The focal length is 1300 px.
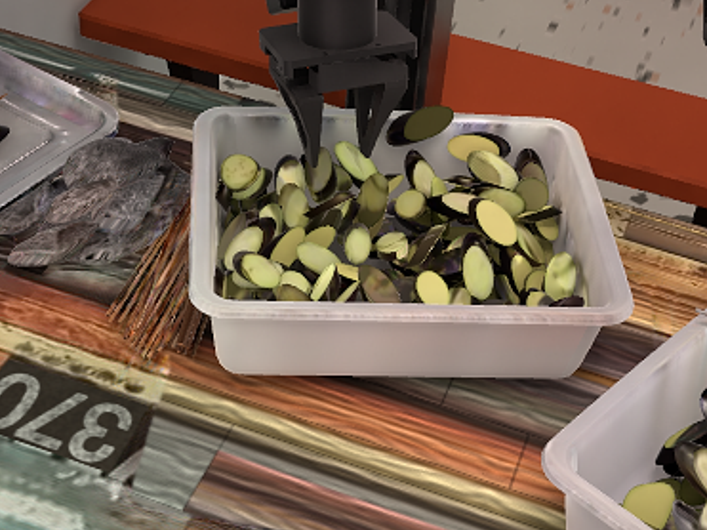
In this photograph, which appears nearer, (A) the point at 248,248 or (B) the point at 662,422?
(B) the point at 662,422

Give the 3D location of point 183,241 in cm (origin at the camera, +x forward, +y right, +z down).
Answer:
(107.0, -14.0, -2.0)

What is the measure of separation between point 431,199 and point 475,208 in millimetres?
40

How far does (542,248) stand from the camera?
1043mm

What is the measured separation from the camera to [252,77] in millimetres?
1821

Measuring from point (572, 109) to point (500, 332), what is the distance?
2.939ft

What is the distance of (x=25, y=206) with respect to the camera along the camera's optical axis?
3.527 ft

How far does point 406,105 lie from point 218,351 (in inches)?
28.14

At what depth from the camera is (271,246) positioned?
3.227ft

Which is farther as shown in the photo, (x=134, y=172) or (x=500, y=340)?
(x=134, y=172)

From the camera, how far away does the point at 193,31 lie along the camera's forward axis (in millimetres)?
1851

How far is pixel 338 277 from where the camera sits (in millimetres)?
958

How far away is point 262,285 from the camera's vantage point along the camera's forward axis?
936mm

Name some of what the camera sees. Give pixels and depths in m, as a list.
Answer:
- steel tray (48, 134): 1.159 m
- eggplant slice (479, 254): 0.997 m
- crumpled grey rag (84, 225): 1.055 m

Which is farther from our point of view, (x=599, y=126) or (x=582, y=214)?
(x=599, y=126)

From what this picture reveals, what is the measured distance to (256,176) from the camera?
1026 mm

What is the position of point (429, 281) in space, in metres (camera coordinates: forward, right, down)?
(0.969, 0.057, 0.012)

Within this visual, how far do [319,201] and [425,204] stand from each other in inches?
3.39
